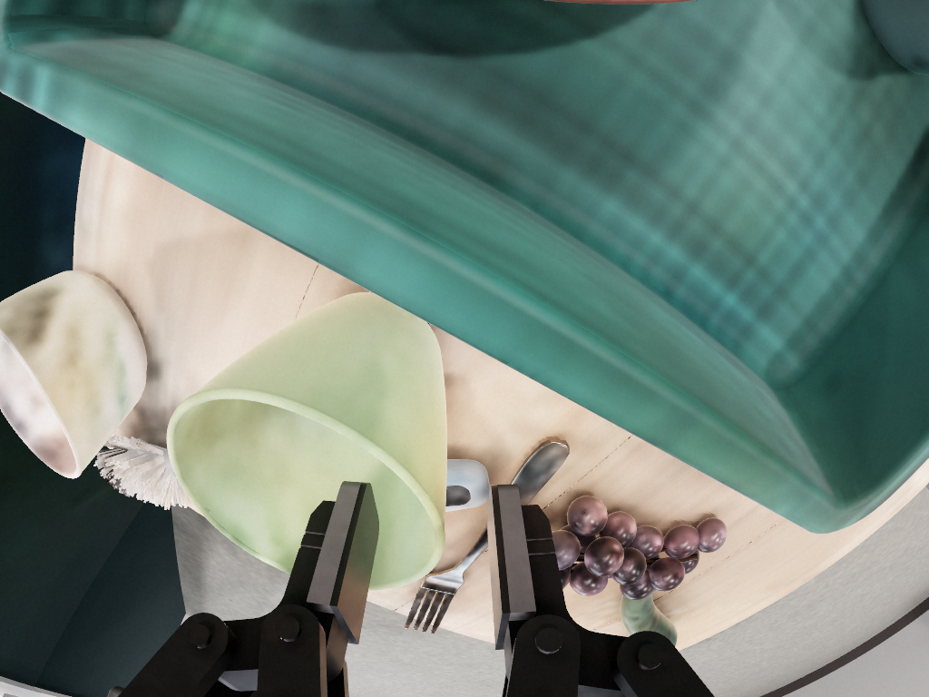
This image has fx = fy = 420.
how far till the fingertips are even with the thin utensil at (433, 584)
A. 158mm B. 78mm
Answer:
B
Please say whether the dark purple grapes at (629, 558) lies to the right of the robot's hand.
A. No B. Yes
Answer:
B
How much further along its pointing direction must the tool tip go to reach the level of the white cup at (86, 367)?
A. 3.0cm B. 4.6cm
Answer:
B
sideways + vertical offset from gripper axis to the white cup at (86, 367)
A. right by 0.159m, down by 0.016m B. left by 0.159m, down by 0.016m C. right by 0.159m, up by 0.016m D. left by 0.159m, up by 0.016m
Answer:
D
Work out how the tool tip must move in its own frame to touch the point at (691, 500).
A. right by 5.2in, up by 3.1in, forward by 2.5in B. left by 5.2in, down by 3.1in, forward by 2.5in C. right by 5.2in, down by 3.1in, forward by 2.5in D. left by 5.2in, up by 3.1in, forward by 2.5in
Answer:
C
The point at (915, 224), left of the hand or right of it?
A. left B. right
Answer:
B
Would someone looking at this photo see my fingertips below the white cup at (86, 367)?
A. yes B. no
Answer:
A
